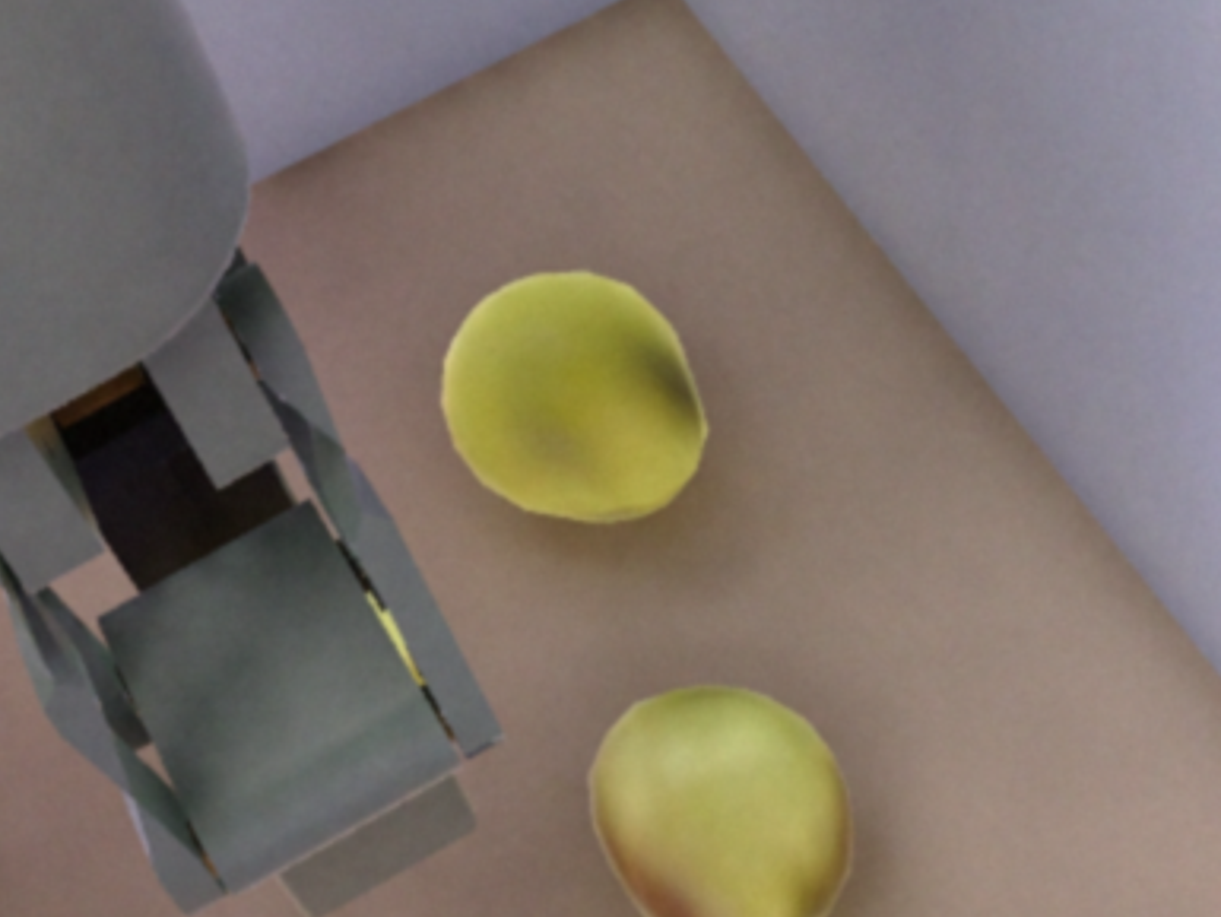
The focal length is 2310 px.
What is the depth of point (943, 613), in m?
0.324
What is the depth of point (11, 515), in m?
0.175
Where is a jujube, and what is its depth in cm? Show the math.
Position in the image: (566, 423)
Opposite edges: (534, 276), (604, 519)
Size in pixels = √((604 − 534)² + (519 − 276)²) = 253 px
Real size ≈ 3.7 cm
Distance from the camera = focal length × real size ÷ size in pixels = 2310 × 3.7 ÷ 253 = 33.8 cm
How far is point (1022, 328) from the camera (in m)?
0.316
